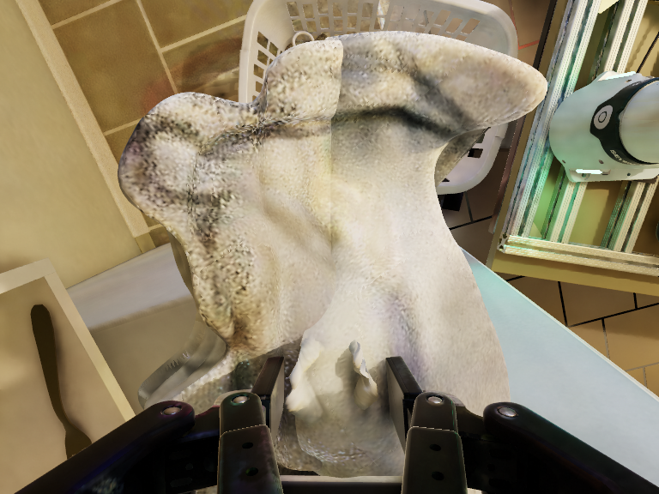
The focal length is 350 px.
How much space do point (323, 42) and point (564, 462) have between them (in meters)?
0.16

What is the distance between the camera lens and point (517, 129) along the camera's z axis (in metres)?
0.72

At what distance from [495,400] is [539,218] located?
642 mm

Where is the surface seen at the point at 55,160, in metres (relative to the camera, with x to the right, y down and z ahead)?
(-0.670, -0.211, 0.864)

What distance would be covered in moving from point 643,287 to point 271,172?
91.1 centimetres

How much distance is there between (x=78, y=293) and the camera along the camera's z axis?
569mm

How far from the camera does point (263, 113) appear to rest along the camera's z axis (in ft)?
0.50

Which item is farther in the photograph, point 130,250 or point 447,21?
point 130,250

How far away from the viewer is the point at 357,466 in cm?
14.2

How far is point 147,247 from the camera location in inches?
43.46

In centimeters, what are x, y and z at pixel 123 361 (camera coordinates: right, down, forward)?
(-18.8, 10.5, 32.3)

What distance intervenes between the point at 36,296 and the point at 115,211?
2.711 ft

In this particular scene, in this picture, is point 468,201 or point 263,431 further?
point 468,201

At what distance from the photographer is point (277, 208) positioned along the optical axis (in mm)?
164

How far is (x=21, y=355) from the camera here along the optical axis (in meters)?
0.31

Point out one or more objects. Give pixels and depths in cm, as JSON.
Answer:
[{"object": "white laundry basket", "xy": [279, 27], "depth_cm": 84.3}, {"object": "dark utensil", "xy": [72, 431], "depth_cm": 32.2}]

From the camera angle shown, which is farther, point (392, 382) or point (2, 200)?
point (2, 200)

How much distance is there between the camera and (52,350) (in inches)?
11.82
